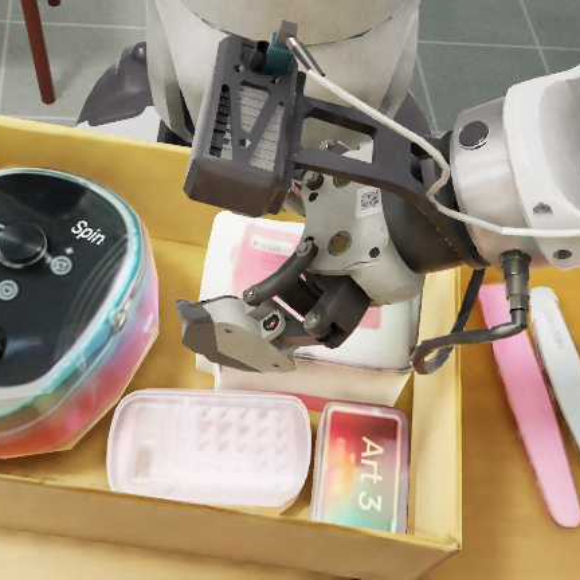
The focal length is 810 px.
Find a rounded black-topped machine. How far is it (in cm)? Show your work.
Location: (7, 255)
Edge pixels: (7, 165), (56, 450)
Apparent size = √((56 − 7)² + (450 − 165)²) = 289 px
Physical size ≈ 17.9 cm
Distance = focal length × physical size / apparent size = 810 × 17.9 / 289 = 50.2 cm
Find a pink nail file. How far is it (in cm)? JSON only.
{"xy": [551, 479], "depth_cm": 53.1}
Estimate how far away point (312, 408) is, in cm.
54.1
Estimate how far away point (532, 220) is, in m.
0.315
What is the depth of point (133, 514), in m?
0.421
